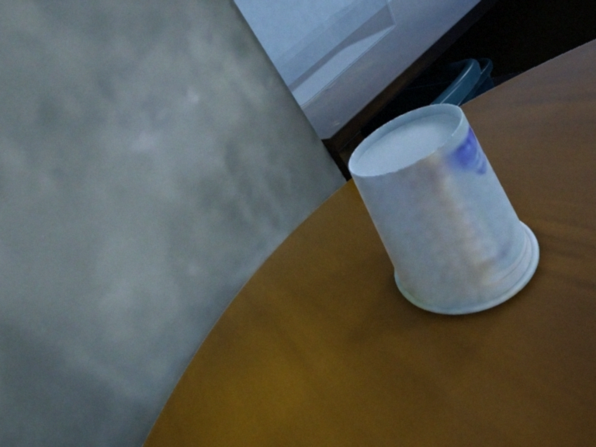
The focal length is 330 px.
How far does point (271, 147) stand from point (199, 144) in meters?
0.059

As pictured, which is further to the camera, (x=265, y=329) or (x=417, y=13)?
(x=417, y=13)

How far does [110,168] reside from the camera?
227 mm

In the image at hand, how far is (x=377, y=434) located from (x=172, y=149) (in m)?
0.217

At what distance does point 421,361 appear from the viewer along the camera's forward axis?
0.476 ft

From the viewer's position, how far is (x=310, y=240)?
270 mm

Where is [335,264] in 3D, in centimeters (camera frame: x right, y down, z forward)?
(2.6, 2.8, 22.9)

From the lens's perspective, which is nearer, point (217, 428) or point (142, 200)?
point (217, 428)

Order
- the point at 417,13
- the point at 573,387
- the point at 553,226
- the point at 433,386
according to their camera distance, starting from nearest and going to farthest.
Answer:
the point at 573,387
the point at 433,386
the point at 553,226
the point at 417,13

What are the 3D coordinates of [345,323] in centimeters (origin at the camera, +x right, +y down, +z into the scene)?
(2.7, 5.6, 18.5)

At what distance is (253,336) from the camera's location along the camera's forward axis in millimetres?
222

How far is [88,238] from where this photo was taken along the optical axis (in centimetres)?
22.9

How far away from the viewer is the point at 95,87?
21.4 cm

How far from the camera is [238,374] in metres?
0.203

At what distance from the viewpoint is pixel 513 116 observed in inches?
9.41

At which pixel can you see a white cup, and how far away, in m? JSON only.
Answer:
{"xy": [448, 180], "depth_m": 0.121}

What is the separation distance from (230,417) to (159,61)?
23.2 cm

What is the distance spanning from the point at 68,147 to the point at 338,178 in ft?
0.706
